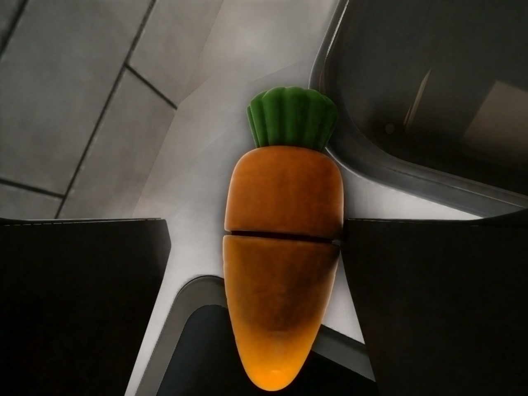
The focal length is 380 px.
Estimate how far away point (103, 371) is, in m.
0.073
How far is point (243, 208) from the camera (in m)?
0.106
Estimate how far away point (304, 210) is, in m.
0.102
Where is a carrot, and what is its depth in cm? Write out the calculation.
Position in the image: (275, 331)
Edge pixels: (228, 308), (323, 316)
Size in pixels = √((323 − 228)² + (316 − 308)²) = 95 px
Actual size ≈ 2.8 cm
Depth = focal length × actual size ÷ size in pixels = 380 × 2.8 ÷ 95 = 11.2 cm
